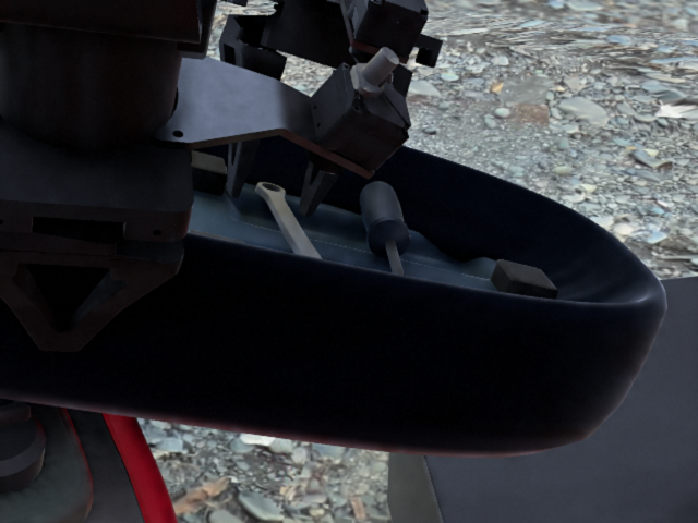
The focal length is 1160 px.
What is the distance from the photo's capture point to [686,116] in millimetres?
1865

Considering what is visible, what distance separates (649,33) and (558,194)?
1.827ft

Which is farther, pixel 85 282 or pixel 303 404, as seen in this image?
pixel 303 404

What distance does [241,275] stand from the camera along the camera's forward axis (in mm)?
426

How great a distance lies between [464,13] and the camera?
7.014ft

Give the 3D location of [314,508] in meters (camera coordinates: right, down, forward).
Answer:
(-0.036, 0.260, 1.224)

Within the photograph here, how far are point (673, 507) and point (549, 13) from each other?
54.62 inches

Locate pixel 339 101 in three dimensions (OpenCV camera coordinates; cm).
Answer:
(-0.3, -5.2, 37.9)

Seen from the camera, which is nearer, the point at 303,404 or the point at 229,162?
the point at 303,404

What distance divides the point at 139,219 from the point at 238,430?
0.158 m

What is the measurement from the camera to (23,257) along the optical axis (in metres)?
0.353

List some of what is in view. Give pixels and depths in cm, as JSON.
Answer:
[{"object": "silver wrench", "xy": [288, 221], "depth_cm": 57.1}, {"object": "dark screwdriver", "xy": [386, 205], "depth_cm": 59.1}]

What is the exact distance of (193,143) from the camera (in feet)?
1.174

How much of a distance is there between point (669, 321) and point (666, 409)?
118mm

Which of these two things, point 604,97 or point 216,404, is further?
point 604,97

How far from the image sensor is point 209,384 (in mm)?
443

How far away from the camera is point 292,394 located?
454 millimetres

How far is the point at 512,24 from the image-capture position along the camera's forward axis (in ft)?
6.908
